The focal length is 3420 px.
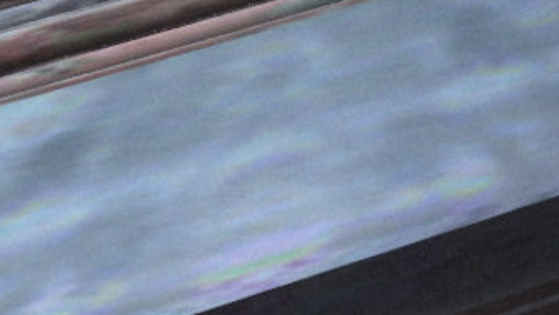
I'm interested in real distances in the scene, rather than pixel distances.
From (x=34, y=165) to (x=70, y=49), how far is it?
19.6cm

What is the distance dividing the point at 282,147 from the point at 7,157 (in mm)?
106

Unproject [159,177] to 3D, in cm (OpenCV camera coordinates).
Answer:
(-4.5, 0.8, 129.0)

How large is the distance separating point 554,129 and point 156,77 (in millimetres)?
157

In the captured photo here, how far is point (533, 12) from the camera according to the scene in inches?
55.09

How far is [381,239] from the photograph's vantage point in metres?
1.276

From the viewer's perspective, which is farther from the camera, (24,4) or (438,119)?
(24,4)

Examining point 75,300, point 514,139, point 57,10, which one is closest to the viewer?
point 75,300

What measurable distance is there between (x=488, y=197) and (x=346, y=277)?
7.2 centimetres

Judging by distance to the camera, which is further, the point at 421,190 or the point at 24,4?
the point at 24,4

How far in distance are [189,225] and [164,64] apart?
0.098 meters

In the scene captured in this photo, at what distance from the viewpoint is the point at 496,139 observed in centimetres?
133.1

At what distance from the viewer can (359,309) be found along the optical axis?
128.0 cm

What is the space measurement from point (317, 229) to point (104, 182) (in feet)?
0.270

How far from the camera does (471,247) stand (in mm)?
1296

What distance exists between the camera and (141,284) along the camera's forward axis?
4.074 ft

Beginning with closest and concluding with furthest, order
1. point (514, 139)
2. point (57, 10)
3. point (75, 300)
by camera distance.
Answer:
1. point (75, 300)
2. point (514, 139)
3. point (57, 10)

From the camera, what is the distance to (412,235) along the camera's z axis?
1280 mm

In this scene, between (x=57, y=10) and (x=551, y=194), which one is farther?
(x=57, y=10)

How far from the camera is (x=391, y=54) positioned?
1.367 metres

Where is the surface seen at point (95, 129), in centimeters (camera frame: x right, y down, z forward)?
(-7.0, -1.1, 130.9)

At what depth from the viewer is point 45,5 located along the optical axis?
1.512 meters

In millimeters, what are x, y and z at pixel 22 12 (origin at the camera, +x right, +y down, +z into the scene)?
(-113, -64, 1507)
